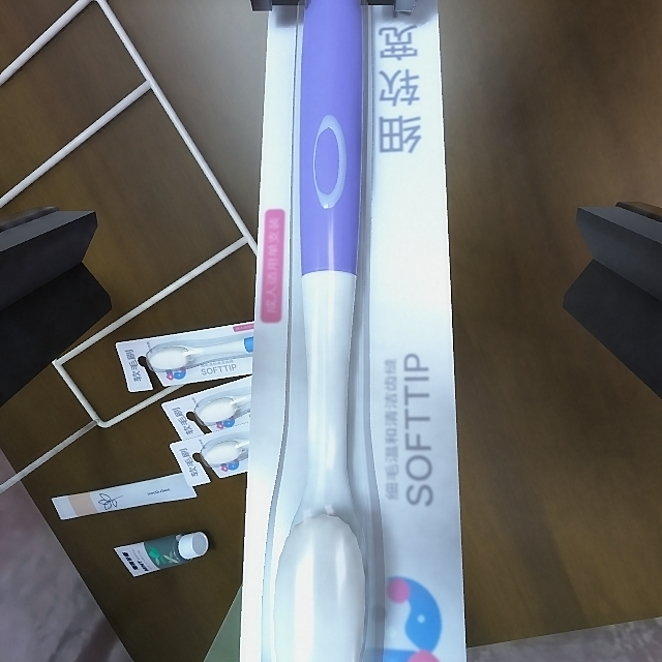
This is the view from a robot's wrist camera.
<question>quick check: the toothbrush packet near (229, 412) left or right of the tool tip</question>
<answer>left</answer>
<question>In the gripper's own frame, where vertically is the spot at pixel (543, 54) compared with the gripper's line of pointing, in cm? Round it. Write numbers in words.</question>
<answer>up six centimetres</answer>
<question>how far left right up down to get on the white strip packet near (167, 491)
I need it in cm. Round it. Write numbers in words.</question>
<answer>left fifteen centimetres, down twenty-eight centimetres</answer>
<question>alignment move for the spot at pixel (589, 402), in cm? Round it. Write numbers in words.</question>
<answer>right seventeen centimetres, down sixteen centimetres</answer>
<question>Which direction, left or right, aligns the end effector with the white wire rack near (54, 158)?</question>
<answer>left</answer>
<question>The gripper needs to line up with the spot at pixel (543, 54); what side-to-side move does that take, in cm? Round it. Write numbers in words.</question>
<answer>right twelve centimetres</answer>
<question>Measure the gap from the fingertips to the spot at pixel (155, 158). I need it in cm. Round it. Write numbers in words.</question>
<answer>thirty-one centimetres</answer>
